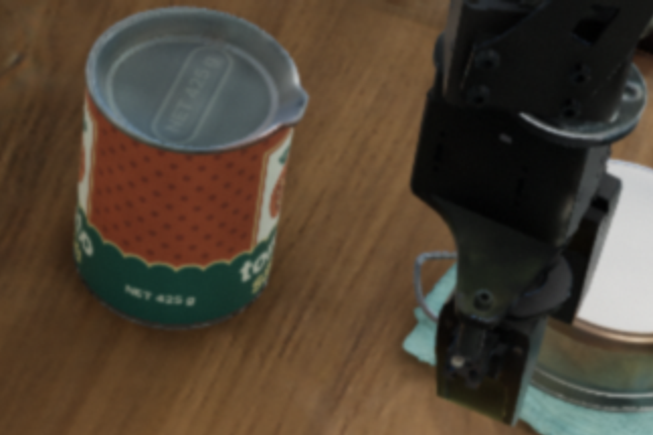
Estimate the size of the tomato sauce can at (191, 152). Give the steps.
Actual size ≈ 10.5 cm
Edges: (179, 329), (201, 8)
Apparent size = √((201 − 179)² + (329 − 8)²) = 322 px
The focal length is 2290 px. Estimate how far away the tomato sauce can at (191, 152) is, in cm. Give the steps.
Distance from the camera = focal length × actual size / apparent size = 2290 × 10.5 / 322 = 74.7 cm
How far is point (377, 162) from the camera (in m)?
0.834
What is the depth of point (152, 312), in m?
0.753
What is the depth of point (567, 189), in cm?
61.0
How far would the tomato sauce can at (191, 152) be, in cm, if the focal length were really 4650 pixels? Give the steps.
Distance from the camera = focal length × actual size / apparent size = 4650 × 10.5 / 322 = 151.6 cm
